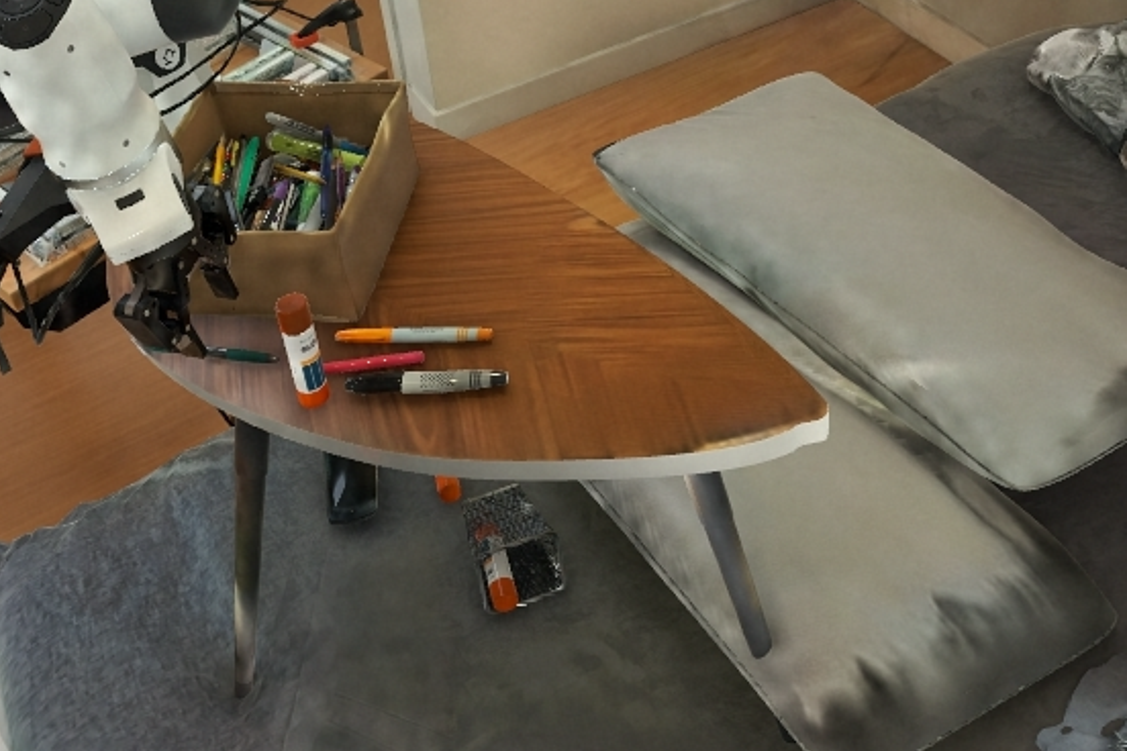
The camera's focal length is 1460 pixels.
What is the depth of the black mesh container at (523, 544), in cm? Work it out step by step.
Real size ≈ 9.8 cm
Endpoints: (474, 557), (559, 536)
Size in pixels = √((559 − 474)² + (557 − 536)²) = 88 px
Distance = focal length × real size / size in pixels = 1460 × 9.8 / 88 = 162.6 cm
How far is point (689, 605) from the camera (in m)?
1.45
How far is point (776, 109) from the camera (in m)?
1.83
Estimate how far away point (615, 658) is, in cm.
152.1
